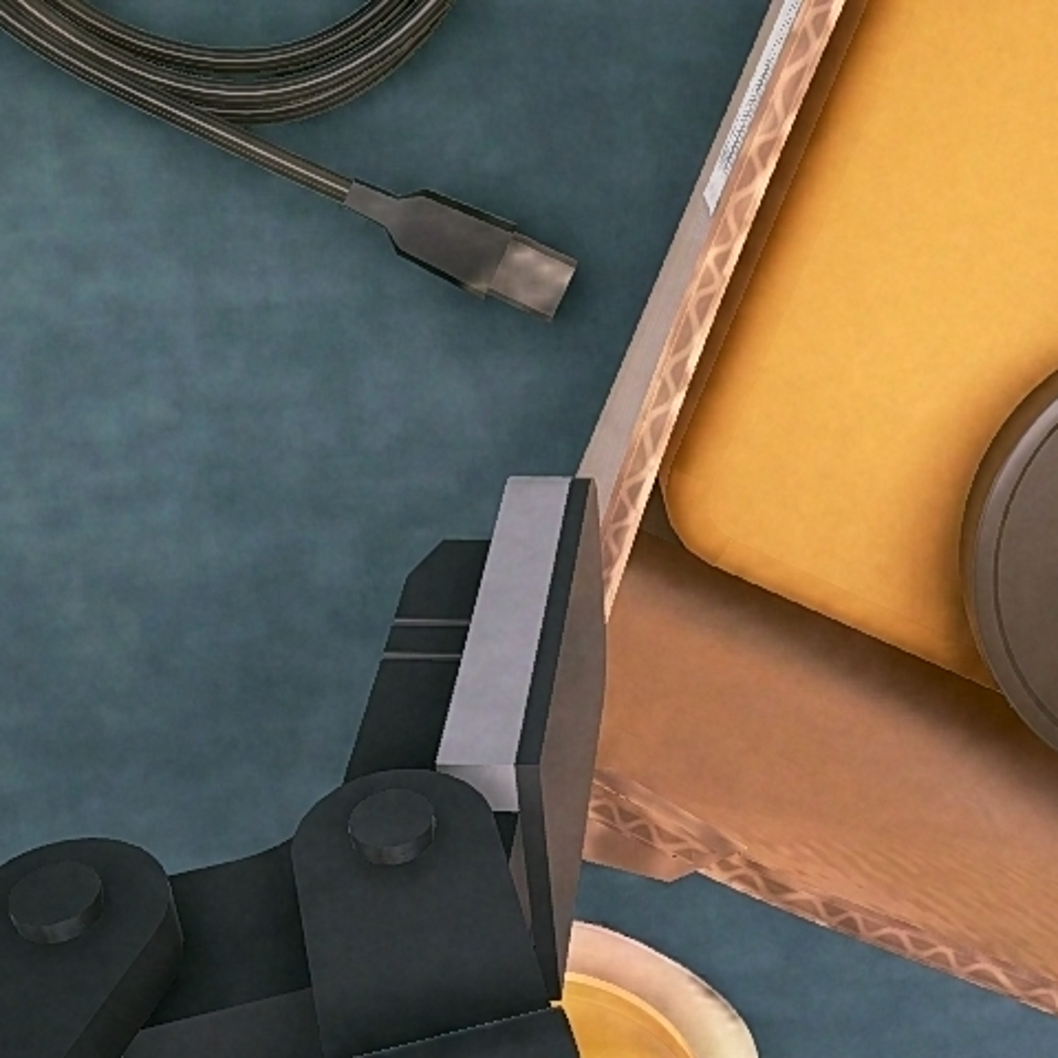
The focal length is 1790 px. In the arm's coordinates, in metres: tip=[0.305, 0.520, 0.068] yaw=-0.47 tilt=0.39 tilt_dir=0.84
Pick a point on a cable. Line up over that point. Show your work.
Cable: at (181, 98)
Where the gripper would land: (739, 389)
Gap right in the picture ~ -0.090 m
Gap up in the picture ~ 0.044 m
Picture right, in the arm's axes = (cos(yaw), sin(yaw)) = (cos(-0.47), sin(-0.47)) = (0.892, -0.453)
Picture up, in the arm's axes = (-sin(yaw), cos(yaw)) = (0.453, 0.892)
Move = gap right * picture right + gap up * picture up = -0.090 * (0.892, -0.453) + 0.044 * (0.453, 0.892) = (-0.060, 0.080) m
New position = tip + move = (0.305, 0.520) + (-0.060, 0.080) = (0.245, 0.600) m
Distance to move = sqrt((-0.060)**2 + 0.080**2) = 0.100 m
Lined up before moving (within 0.02 m)? 0.100 >= 0.02, so no
